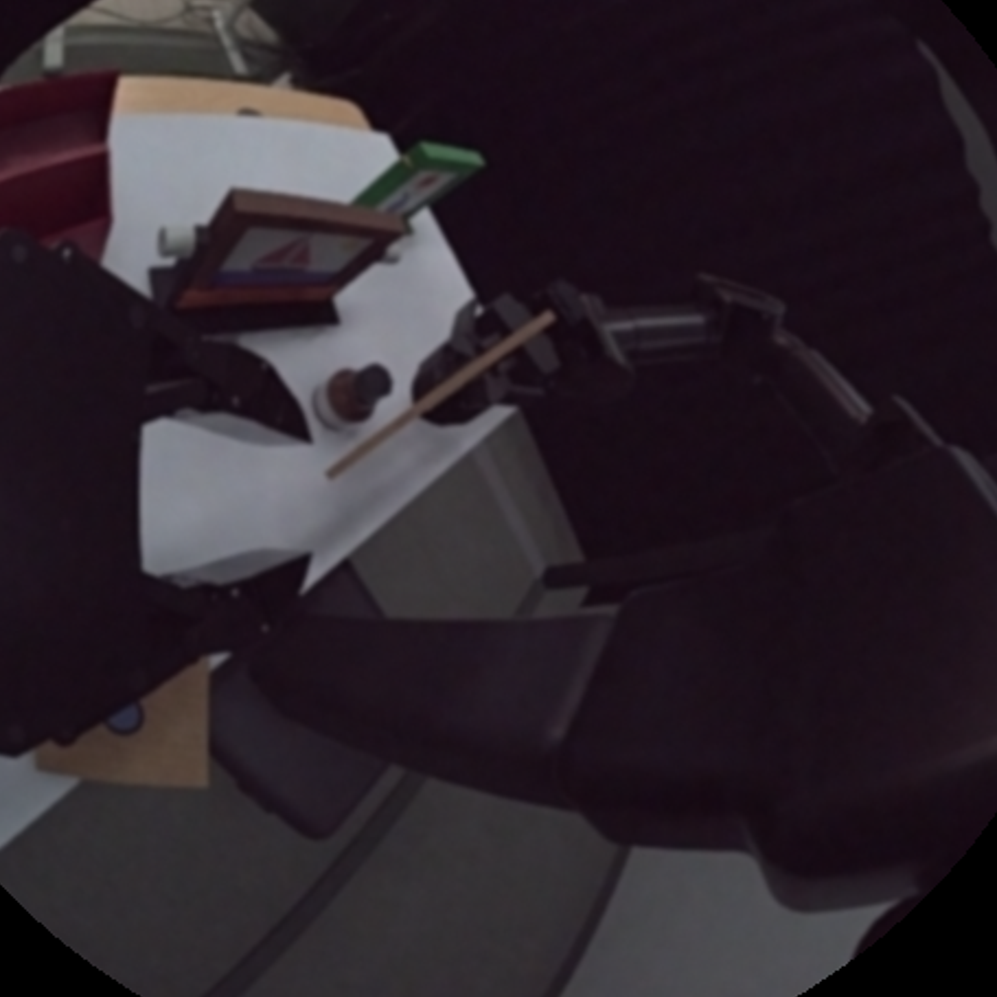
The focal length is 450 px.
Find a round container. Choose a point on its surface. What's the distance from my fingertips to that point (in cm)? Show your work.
Where the fingertips would meet: pixel (288, 497), depth: about 18.0 cm
Round container: pixel (338, 386), depth: about 37.2 cm
Ahead = object depth - fingertip depth = 37.2 - 18.0 = 19.2 cm
Right of the fingertips: about -3.5 cm
Down from the fingertips: about -7.1 cm
Distance = sqrt(ahead^2 + right^2 + down^2) = sqrt(19.2^2 + (-3.5)^2 + (-7.1)^2) = 20.8 cm
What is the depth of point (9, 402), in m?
0.041
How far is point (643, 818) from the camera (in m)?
0.204
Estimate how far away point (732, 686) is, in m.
0.223
